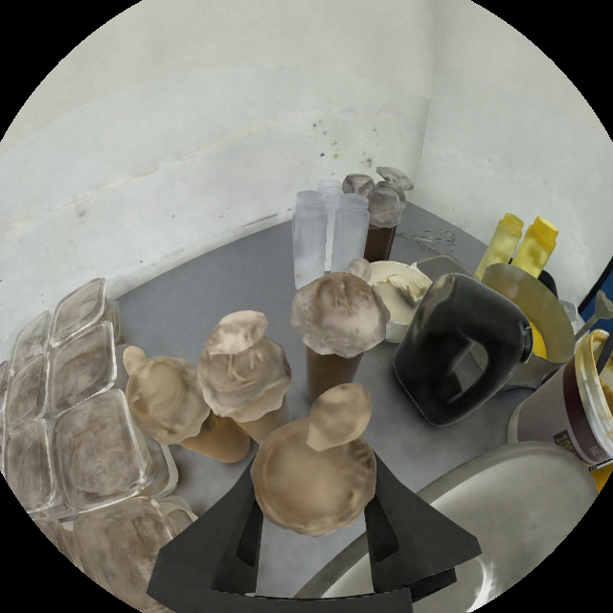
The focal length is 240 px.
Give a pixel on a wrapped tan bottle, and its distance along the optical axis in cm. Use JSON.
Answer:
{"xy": [306, 487], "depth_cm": 7.1}

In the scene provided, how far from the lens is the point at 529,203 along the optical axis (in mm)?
544

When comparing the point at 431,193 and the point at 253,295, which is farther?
the point at 431,193

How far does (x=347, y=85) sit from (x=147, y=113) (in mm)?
504

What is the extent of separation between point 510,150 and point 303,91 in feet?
2.440

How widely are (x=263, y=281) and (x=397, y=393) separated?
0.316 meters

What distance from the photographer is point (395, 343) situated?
1.197ft

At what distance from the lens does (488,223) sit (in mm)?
735

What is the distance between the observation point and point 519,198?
56.9cm

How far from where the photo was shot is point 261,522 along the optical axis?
0.261ft

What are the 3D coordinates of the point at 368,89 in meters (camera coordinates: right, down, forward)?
(0.182, -0.641, 0.485)

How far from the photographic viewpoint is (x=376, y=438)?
0.265 meters

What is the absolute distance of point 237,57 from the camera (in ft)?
0.914

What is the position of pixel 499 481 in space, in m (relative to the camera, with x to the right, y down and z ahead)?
(0.205, 0.186, 0.145)

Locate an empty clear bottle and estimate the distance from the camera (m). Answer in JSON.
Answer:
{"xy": [346, 219], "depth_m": 0.326}

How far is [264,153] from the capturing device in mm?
477

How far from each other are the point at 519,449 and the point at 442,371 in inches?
5.50

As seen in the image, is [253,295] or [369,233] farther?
[253,295]

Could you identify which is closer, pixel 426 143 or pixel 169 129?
pixel 169 129
